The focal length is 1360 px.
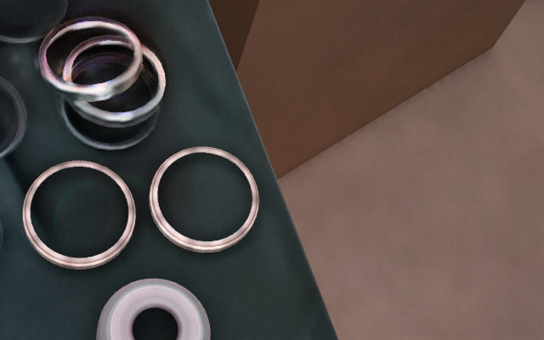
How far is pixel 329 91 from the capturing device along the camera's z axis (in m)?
1.431

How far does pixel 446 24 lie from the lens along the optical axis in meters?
1.497

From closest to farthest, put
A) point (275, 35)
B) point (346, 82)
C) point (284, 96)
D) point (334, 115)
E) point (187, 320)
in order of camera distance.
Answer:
1. point (187, 320)
2. point (275, 35)
3. point (284, 96)
4. point (346, 82)
5. point (334, 115)

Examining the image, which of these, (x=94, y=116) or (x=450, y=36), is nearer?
(x=94, y=116)

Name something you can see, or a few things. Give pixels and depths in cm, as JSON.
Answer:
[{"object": "sleeve", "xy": [190, 309], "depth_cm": 82.1}, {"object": "metal ring", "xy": [78, 263], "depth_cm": 84.1}]

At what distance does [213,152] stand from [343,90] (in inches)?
23.61

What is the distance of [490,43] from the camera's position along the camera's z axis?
67.98 inches

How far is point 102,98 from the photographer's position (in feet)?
2.854

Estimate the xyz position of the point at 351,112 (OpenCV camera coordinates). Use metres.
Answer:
(0.092, -0.067, 1.578)

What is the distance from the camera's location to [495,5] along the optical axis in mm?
1566

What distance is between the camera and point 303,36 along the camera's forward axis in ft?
3.963

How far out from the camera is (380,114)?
1682 mm

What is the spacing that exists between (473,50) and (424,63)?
0.427 ft

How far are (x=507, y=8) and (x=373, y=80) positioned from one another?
222mm

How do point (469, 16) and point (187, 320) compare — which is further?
point (469, 16)

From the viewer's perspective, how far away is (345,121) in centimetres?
160.0

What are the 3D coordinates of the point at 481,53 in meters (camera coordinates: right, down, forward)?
(0.270, -0.150, 1.744)

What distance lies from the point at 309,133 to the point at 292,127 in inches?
2.96
